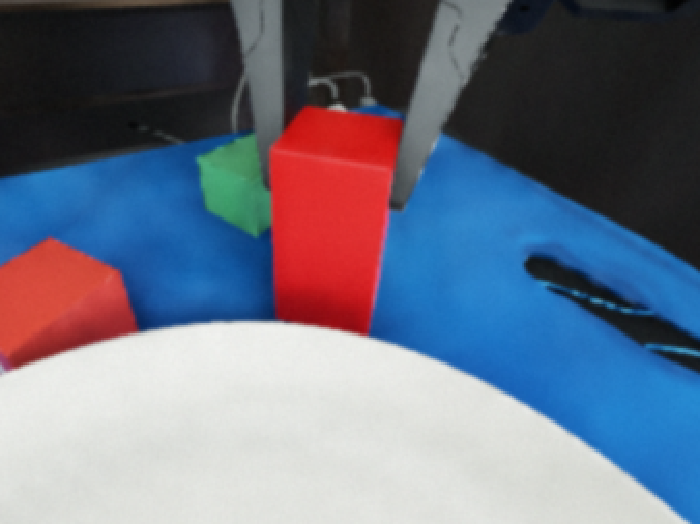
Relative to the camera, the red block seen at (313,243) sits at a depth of 0.108 meters.
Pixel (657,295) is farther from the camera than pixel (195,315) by 0.023 meters.
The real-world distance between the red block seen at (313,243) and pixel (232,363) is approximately 0.035 meters.
